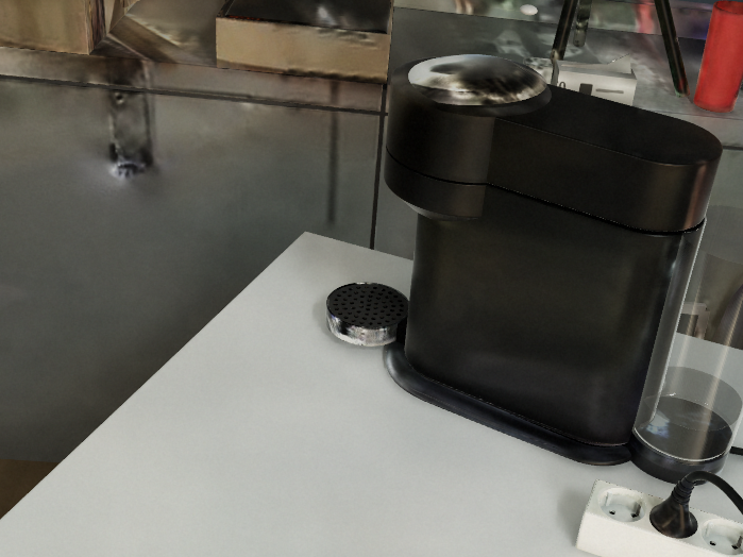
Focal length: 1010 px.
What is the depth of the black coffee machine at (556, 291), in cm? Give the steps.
Actual size ≈ 33.4 cm
Edges: (554, 85), (558, 454)
Size in the image = √((558 - 554)² + (454 - 85)²) = 369 px
Distance = focal length × actual size / size in the image = 1010 × 33.4 / 369 = 91.4 cm
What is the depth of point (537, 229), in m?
0.854
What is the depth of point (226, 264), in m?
1.683
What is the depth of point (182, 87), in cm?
151.8
